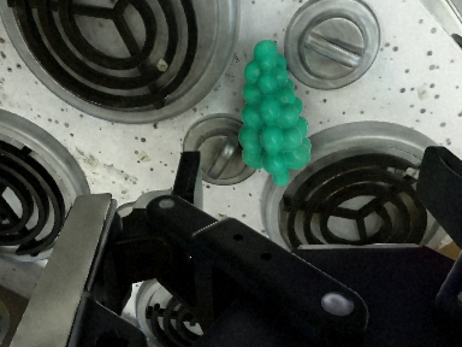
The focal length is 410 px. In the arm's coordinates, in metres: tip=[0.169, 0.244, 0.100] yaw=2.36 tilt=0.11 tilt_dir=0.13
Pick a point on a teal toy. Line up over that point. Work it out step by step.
Teal toy: pixel (279, 118)
Spot straight below the gripper: (292, 95)
Offset right in the image ≈ -0.008 m
Offset up in the image ≈ -0.009 m
Image right, in the arm's axes = (cos(yaw), sin(yaw)) = (cos(2.36), sin(2.36)) = (-0.710, 0.704)
Image up, in the arm's axes = (-sin(yaw), cos(yaw)) = (-0.704, -0.710)
Move = offset right × image right + offset up × image up = -0.008 × (-0.710, 0.704) + (-0.009) × (-0.704, -0.710) = (0.012, 0.001) m
Target = tip + move = (0.169, 0.244) + (0.012, 0.001) = (0.181, 0.245) m
Distance to move = √(0.012² + 0.001²) = 0.012 m
Already lined up (within 0.02 m)? 0.012 < 0.02, so yes
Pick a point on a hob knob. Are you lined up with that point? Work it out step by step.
Hob knob: pixel (339, 36)
Spot straight below the gripper: (292, 95)
Offset right in the image ≈ 0.023 m
Offset up in the image ≈ 0.029 m
Image right, in the arm's axes = (cos(yaw), sin(yaw)) = (cos(2.36), sin(2.36)) = (-0.710, 0.704)
Image up, in the arm's axes = (-sin(yaw), cos(yaw)) = (-0.704, -0.710)
Move = offset right × image right + offset up × image up = 0.023 × (-0.710, 0.704) + 0.029 × (-0.704, -0.710) = (-0.037, -0.004) m
Target = tip + move = (0.169, 0.244) + (-0.037, -0.004) = (0.132, 0.240) m
Distance to move = √((-0.037)² + (-0.004)²) = 0.037 m
Lined up (within 0.02 m)? 0.037 ≥ 0.02, so no
